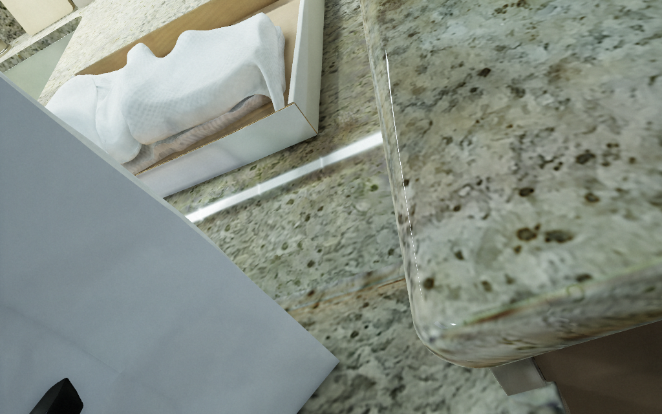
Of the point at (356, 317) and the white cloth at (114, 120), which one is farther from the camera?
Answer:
The white cloth at (114, 120).
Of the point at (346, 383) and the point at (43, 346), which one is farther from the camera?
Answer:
The point at (346, 383).
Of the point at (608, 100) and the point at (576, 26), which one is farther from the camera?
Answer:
The point at (576, 26).
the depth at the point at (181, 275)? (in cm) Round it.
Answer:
27 cm.
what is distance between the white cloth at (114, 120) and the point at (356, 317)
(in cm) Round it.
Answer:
39 cm.
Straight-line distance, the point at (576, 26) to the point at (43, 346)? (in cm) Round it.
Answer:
28 cm.
